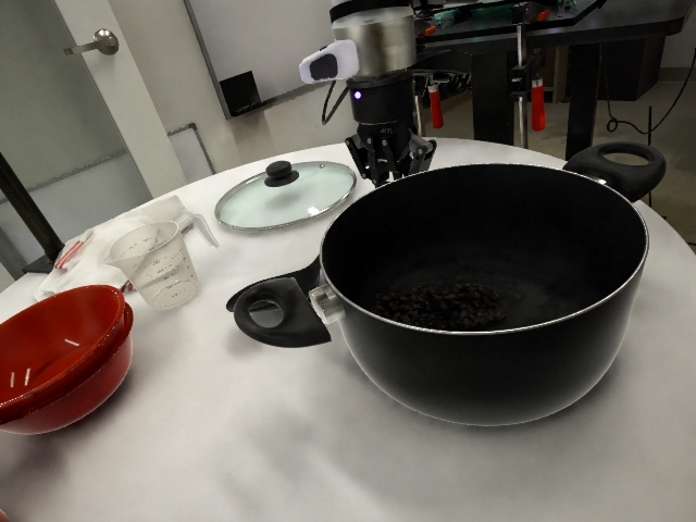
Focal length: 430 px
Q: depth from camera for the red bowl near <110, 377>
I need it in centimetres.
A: 39 cm.
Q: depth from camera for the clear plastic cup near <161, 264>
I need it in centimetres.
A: 48 cm.
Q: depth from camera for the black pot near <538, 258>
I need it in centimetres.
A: 44 cm.
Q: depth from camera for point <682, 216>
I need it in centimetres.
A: 165 cm.
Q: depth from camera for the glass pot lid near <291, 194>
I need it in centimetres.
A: 67 cm.
